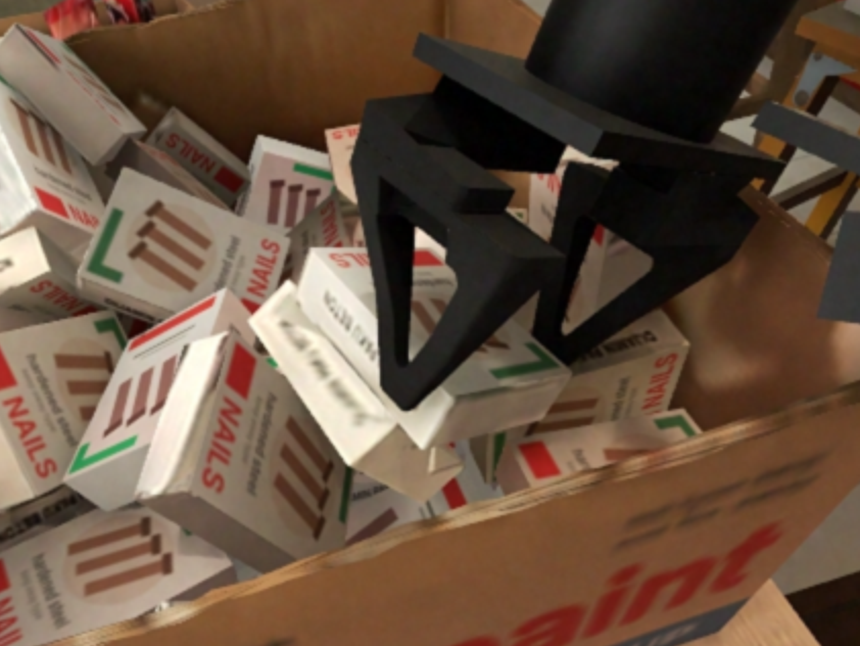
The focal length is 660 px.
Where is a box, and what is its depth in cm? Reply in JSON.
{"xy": [15, 420], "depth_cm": 26.3}
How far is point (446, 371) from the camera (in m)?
0.195
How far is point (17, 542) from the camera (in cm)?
28.2
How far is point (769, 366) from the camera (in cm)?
24.7
